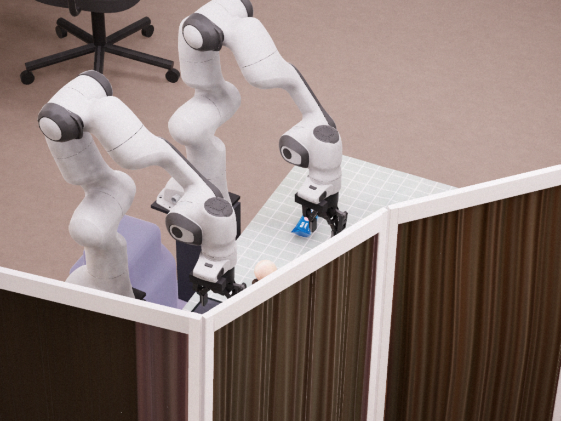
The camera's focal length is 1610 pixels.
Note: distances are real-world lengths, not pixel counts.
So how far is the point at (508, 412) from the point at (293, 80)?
About 1.14 metres.
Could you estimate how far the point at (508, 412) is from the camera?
About 3.61 metres.
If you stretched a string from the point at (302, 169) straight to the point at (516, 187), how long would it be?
About 1.69 metres.
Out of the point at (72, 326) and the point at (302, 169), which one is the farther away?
The point at (302, 169).
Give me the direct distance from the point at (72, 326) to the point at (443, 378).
About 0.88 metres.
